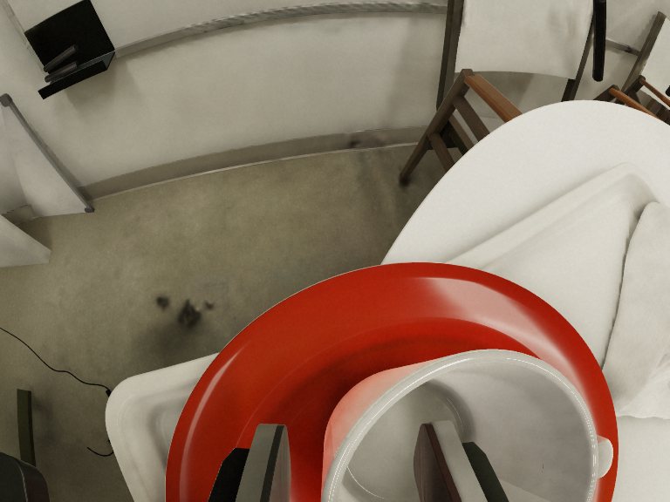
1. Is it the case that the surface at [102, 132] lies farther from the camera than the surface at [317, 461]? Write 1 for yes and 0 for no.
1
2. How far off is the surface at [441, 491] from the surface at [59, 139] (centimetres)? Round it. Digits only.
119
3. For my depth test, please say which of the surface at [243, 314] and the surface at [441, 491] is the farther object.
surface at [243, 314]
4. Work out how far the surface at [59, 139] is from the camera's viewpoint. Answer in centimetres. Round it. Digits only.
76
